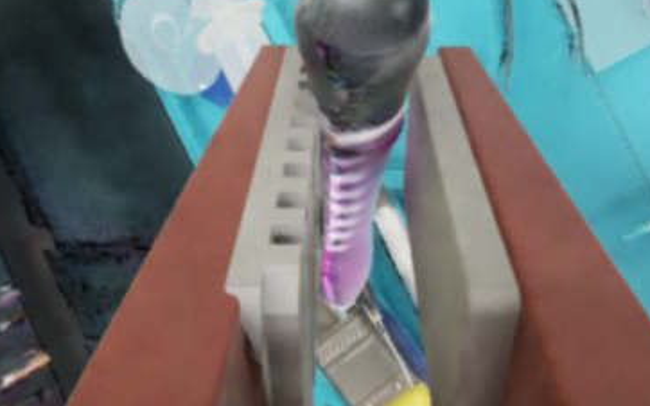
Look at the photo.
estimated 3D distance, the purple screwdriver at pixel x=347, y=47 to the clear syringe at pixel x=245, y=29 (cm) = 15
straight-line distance the spot at x=90, y=169 to the spot at x=351, y=344 (cm) = 13
depth of the clear syringe at pixel x=245, y=29 (cm) = 19
